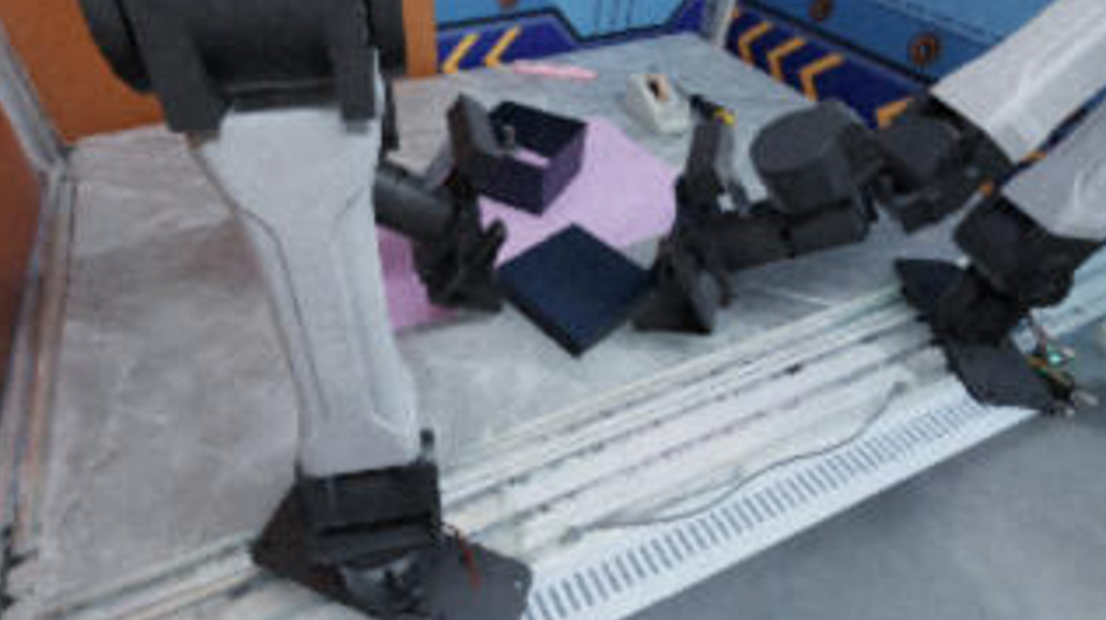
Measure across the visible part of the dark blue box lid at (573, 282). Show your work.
True size ≈ 12.8 cm
Opposite edges: (532, 248), (622, 324)
Apparent size = √((622 - 532)² + (324 - 248)²) = 118 px
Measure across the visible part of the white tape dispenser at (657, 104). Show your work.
True size ≈ 12.2 cm
Opposite edges: (629, 80), (689, 130)
Apparent size = √((689 - 629)² + (130 - 80)²) = 78 px
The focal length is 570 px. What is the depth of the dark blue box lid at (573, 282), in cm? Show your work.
Distance = focal length × true size / apparent size = 570 × 12.8 / 118 = 61.8 cm
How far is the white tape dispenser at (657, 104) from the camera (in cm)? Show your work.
Distance = focal length × true size / apparent size = 570 × 12.2 / 78 = 89.2 cm
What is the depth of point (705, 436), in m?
0.510
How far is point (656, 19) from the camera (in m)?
1.139
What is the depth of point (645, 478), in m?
0.472
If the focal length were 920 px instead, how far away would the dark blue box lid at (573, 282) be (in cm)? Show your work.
Distance = focal length × true size / apparent size = 920 × 12.8 / 118 = 99.8 cm
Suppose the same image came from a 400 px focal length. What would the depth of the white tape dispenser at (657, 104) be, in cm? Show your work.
Distance = focal length × true size / apparent size = 400 × 12.2 / 78 = 62.6 cm
